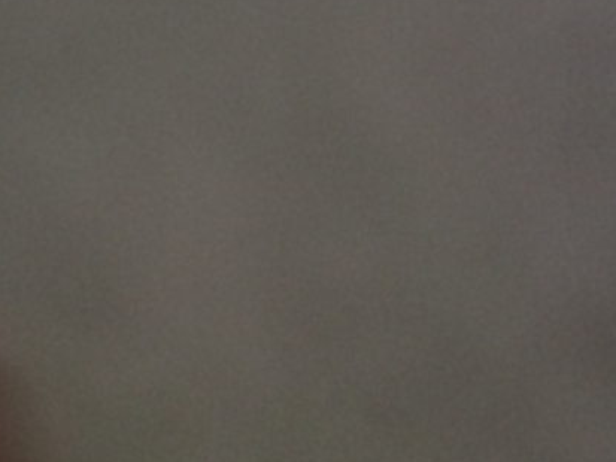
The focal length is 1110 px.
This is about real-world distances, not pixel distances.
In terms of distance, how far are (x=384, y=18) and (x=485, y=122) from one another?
0.074m

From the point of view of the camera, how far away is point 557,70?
57.8 centimetres

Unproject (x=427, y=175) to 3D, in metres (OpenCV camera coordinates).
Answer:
(0.059, -0.028, 0.578)

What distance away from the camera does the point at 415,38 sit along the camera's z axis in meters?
0.566

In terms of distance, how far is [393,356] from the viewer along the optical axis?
59.0cm

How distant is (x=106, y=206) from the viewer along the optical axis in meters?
0.558

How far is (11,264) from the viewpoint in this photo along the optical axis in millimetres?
556

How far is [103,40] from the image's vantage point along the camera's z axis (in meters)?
0.546

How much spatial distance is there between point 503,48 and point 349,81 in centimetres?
7.7

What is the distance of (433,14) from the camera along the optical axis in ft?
1.855

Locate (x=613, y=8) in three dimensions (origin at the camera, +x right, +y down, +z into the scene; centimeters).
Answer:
(14.8, -10.9, 57.7)

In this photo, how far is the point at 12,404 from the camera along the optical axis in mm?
568

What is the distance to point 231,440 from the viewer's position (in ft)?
1.924

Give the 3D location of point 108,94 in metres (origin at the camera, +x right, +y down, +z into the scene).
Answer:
(-0.100, -0.068, 0.550)

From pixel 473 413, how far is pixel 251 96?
205 millimetres
